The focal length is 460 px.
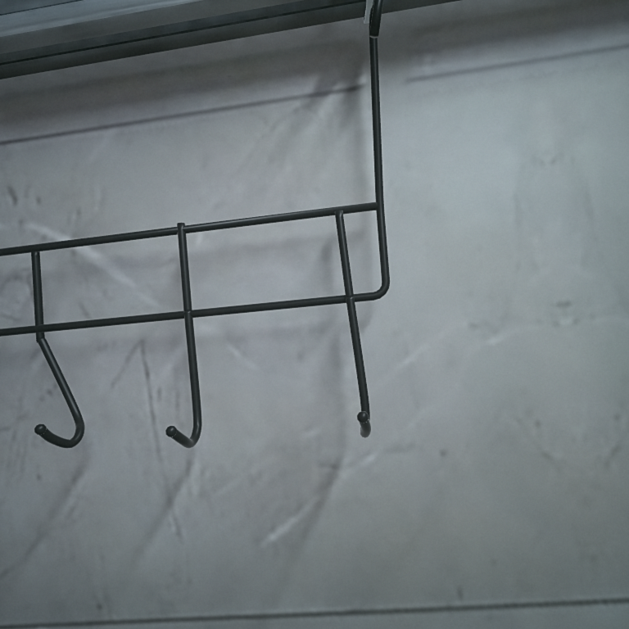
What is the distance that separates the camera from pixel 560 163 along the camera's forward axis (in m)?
0.217

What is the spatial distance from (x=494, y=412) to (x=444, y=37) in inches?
7.16

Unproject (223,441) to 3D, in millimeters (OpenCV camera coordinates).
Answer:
(-46, 64, 231)

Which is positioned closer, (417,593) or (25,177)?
(417,593)

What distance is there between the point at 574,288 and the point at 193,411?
18.5 centimetres

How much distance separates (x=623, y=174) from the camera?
214 millimetres

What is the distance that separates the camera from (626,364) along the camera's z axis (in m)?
0.212

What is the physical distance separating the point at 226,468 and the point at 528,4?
10.56 inches

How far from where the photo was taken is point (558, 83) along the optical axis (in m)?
0.217

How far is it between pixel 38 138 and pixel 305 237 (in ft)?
0.497

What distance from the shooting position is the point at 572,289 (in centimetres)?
21.5

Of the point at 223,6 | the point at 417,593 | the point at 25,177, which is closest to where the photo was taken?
the point at 223,6

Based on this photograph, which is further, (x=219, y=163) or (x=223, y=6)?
(x=219, y=163)

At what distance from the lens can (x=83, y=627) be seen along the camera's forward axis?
0.237 meters

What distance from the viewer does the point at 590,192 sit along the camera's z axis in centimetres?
21.5

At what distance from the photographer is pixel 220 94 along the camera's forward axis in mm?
234

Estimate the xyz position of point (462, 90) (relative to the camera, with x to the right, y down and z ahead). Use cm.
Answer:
(7.1, -10.8, 22.2)
